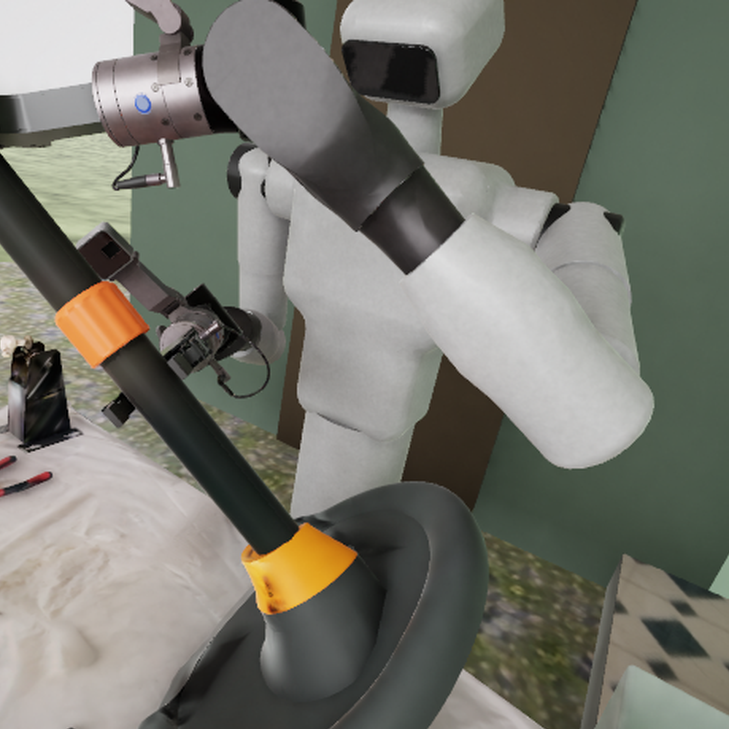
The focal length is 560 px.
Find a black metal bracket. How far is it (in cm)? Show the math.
Position in the image: (30, 374)
Opposite edges: (11, 335), (44, 447)
Size in the image = sqrt((44 - 11)^2 + (447 - 335)^2) = 117 px
Actual size ≈ 21.4 cm
Distance from the camera = focal length * actual size / size in the image = 560 * 21.4 / 117 = 102.4 cm
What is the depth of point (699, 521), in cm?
172.0
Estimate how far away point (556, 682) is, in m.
1.542
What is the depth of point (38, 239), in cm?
42.2
